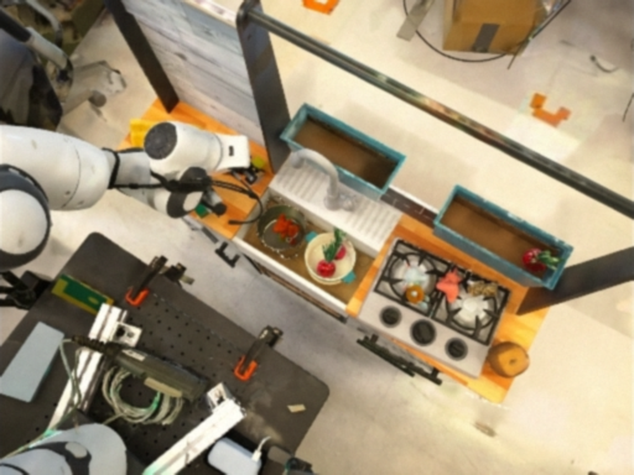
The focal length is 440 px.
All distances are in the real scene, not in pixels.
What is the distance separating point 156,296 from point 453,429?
1.113 m

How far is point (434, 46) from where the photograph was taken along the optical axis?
189.4cm

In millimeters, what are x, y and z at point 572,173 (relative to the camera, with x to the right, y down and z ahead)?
(327, -82, 567)

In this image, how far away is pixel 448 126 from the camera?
1.788m

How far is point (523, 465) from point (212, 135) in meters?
1.415

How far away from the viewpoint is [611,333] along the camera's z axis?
1.552 meters

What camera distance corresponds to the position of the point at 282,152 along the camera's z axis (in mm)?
1095

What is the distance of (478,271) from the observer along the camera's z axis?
104.6 centimetres

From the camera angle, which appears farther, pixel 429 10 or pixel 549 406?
pixel 429 10

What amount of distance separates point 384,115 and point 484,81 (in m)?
0.448

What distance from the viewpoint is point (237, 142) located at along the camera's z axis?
0.894 meters

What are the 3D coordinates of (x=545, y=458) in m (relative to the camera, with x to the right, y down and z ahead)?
(0.749, 0.724, 1.452)

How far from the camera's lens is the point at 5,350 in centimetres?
88.3

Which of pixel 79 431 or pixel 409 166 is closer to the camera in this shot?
pixel 79 431

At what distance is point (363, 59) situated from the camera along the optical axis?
74.27 inches

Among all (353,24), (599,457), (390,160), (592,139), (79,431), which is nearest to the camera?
(79,431)

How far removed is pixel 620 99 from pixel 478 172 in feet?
2.225
